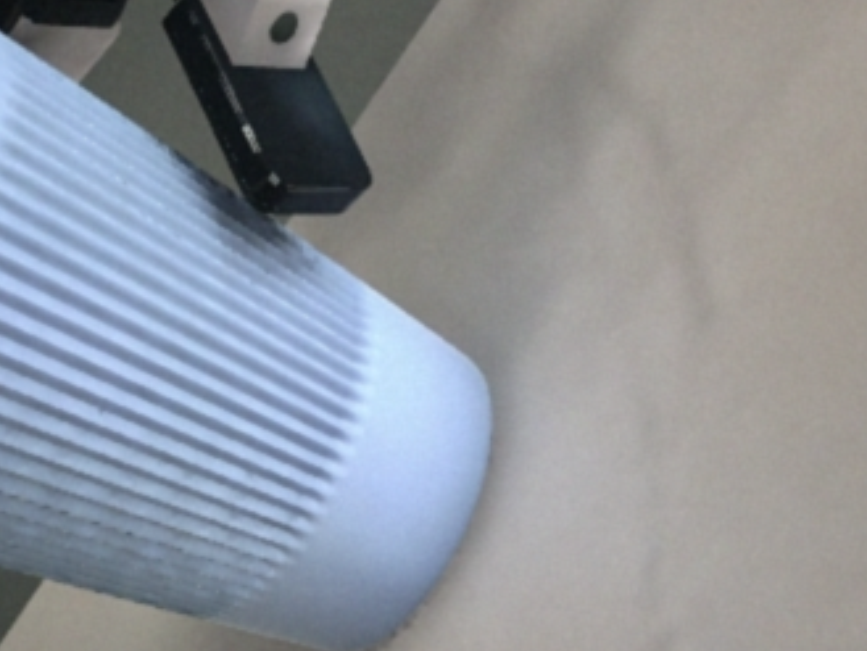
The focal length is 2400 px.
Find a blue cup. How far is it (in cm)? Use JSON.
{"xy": [11, 241], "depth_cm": 34.2}
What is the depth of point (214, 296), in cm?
36.1
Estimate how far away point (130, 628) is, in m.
0.49
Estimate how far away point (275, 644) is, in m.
0.43
